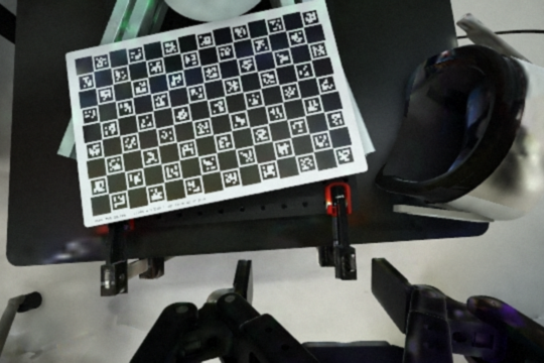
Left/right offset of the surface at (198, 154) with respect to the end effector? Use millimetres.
left 94 mm
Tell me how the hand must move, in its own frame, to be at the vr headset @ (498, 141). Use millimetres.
right 181 mm, up 80 mm, forward 80 mm
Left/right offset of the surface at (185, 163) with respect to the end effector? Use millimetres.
left 108 mm
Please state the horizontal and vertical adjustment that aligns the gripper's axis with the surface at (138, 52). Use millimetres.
left 167 mm, up 180 mm
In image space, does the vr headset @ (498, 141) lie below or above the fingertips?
above
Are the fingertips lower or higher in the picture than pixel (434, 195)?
lower
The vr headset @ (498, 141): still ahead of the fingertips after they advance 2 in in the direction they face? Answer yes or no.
yes
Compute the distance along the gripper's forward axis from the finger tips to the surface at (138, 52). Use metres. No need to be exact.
approx. 0.15 m
